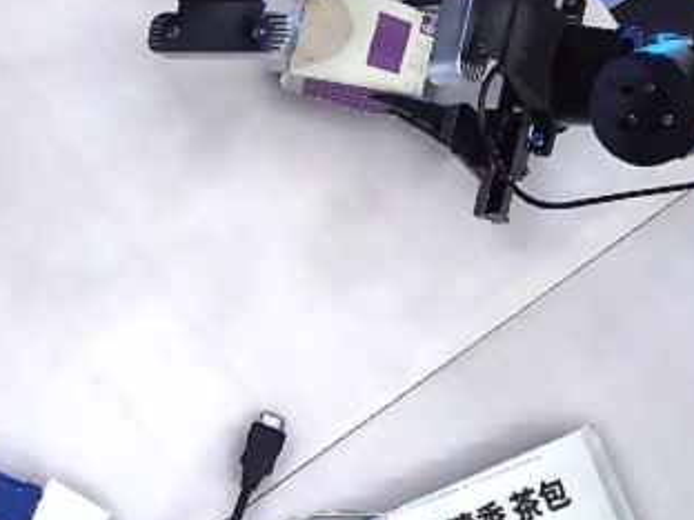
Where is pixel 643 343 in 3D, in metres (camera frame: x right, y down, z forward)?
(0.165, 0.046, 1.854)

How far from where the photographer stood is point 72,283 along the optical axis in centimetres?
179.6

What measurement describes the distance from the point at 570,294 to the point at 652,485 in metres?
0.115

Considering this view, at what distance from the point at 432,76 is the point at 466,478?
0.739ft

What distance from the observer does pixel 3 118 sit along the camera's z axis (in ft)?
5.924

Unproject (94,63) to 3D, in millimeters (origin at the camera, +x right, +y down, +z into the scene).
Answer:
(-139, -108, 1821)

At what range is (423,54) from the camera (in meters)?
1.828

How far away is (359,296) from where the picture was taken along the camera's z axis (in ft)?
5.992

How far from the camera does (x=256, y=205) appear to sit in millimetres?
1825

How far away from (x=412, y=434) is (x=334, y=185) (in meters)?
0.144

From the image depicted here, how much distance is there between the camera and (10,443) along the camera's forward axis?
1773 millimetres

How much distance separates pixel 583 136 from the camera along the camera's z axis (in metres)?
1.869

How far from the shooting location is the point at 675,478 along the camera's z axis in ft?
6.045

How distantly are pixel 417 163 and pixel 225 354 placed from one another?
0.506 feet
